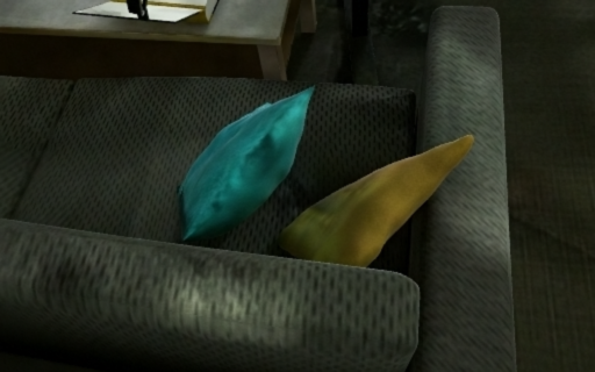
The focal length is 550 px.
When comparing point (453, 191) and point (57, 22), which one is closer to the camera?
point (453, 191)

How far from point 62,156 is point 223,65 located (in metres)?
0.559

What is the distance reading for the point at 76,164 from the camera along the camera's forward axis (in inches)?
46.83

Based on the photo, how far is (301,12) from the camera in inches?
71.34

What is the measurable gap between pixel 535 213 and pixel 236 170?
97.8cm

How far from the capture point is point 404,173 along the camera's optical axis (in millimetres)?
734

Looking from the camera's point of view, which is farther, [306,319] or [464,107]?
[464,107]

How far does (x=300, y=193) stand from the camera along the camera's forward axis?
1045mm

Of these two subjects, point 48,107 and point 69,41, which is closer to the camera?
point 48,107

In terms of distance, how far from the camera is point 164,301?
0.619 meters

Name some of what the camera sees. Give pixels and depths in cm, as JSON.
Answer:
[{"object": "teal pillow", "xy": [221, 179], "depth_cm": 80.5}, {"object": "yellow pillow", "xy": [391, 194], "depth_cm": 71.6}]

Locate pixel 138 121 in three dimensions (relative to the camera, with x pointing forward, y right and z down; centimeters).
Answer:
(121.2, -35.0, -14.2)

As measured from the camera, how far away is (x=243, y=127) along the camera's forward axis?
0.884m

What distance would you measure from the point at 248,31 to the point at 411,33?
0.767 m

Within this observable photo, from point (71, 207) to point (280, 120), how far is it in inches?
21.98

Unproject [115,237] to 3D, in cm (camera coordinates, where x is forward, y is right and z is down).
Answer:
(68.4, -22.7, 6.4)

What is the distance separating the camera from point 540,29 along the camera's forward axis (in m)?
1.793

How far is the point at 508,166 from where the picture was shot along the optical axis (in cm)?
153.7
